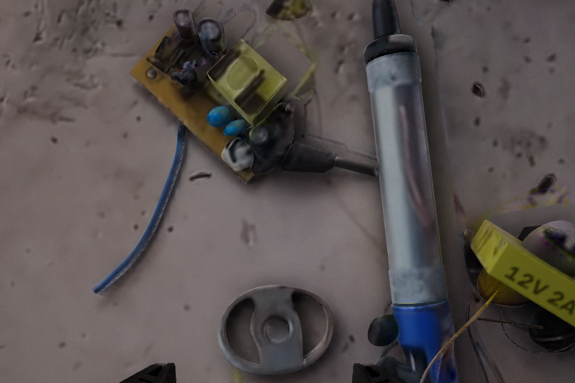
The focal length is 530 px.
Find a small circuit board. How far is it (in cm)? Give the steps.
Pixel: (233, 84)
Endpoints: (217, 156), (287, 82)
Apparent size = √((287 − 217)² + (156 − 82)²) = 102 px
Physical size ≈ 3.6 cm
Distance from the camera = focal length × physical size / apparent size = 530 × 3.6 / 102 = 18.7 cm
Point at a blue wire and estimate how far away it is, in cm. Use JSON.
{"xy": [154, 225], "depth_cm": 18.8}
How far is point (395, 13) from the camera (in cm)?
18.3
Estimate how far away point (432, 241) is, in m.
0.172
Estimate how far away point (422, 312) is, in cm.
16.8
